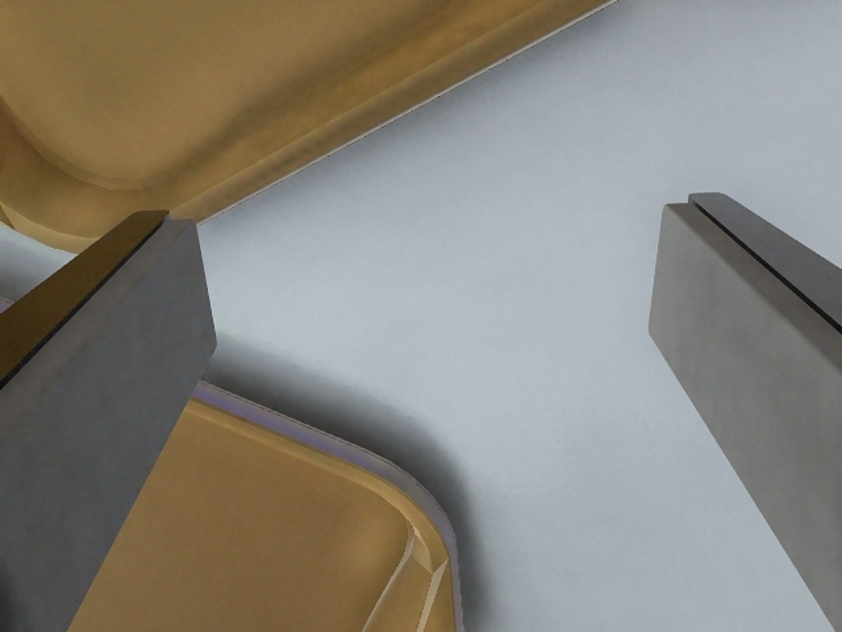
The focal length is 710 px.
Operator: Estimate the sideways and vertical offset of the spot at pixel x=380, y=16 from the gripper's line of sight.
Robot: 0.009 meters to the left, 0.026 meters up
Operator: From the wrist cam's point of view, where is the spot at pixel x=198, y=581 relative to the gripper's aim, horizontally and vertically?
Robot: 0.076 meters to the left, 0.152 meters down
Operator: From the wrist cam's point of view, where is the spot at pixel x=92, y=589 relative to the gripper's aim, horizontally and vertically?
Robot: 0.119 meters to the left, 0.167 meters down
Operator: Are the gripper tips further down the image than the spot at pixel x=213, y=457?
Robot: no
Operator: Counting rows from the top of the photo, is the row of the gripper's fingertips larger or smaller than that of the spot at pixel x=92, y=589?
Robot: smaller
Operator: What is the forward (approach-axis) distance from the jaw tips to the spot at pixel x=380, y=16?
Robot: about 0.067 meters
